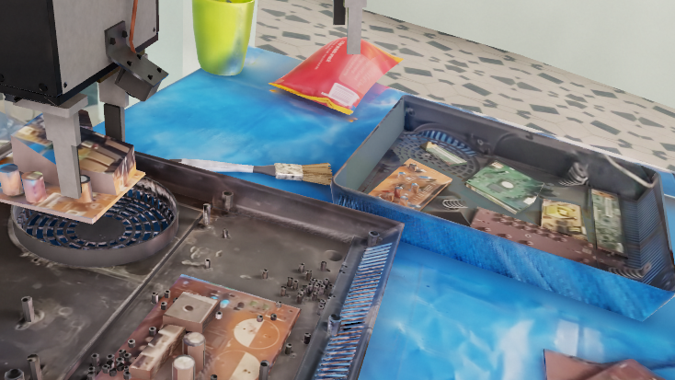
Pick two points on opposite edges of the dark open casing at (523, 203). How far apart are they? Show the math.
Real size ≈ 35.2 cm
Endpoints: (357, 148), (673, 253)
Size in the image = sqrt((673 - 357)^2 + (253 - 148)^2) = 333 px
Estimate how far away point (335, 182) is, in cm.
61.8
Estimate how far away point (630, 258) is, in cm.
69.8
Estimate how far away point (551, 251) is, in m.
0.668
